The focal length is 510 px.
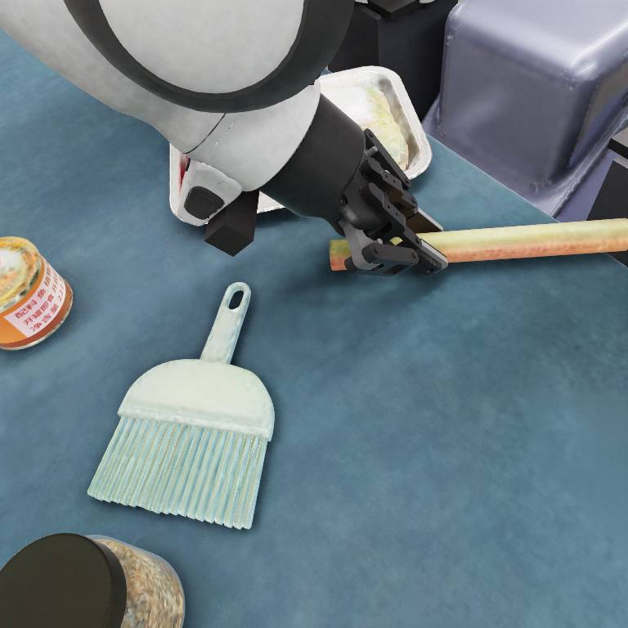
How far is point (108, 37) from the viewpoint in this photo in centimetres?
16.7

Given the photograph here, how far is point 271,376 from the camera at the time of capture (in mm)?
400

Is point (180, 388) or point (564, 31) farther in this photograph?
point (564, 31)

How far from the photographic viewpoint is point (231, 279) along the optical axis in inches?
18.07

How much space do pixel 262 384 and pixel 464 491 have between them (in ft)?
0.519

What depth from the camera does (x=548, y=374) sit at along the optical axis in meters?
0.371

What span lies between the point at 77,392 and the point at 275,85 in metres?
0.328

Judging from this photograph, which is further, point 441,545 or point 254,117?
point 441,545

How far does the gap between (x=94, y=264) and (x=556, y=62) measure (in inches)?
20.29

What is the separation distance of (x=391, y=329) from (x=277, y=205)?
0.527 ft

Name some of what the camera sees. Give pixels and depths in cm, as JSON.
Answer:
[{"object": "long rod", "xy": [511, 240], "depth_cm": 41.0}, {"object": "hand brush", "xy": [156, 454], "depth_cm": 36.6}]

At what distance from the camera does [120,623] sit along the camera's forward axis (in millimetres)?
245

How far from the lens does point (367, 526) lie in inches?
13.07

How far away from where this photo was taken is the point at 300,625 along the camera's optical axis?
0.307 m

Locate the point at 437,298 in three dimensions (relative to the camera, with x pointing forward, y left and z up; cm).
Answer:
(41.9, -10.1, 1.2)

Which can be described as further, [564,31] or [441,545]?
[564,31]

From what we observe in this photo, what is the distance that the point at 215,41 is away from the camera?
0.529ft

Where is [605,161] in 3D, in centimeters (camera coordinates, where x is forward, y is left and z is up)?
(63.6, -36.2, 18.9)
